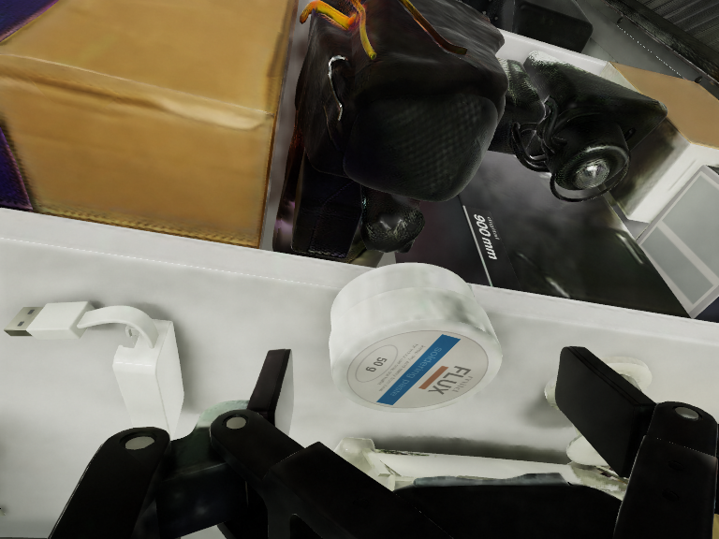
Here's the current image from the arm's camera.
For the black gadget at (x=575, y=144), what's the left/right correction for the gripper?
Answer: 20.1 centimetres right
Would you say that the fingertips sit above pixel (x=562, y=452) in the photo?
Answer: yes
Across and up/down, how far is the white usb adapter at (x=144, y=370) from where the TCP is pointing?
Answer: 10.2 centimetres left / 1.0 centimetres down
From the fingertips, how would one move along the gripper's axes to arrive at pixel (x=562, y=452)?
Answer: 12.9 centimetres right / 13.5 centimetres down / 12.0 centimetres forward
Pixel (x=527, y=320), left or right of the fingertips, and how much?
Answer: 5.7 centimetres right
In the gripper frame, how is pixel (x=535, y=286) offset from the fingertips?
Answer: 13.2 centimetres right / 3.5 centimetres down / 19.3 centimetres forward
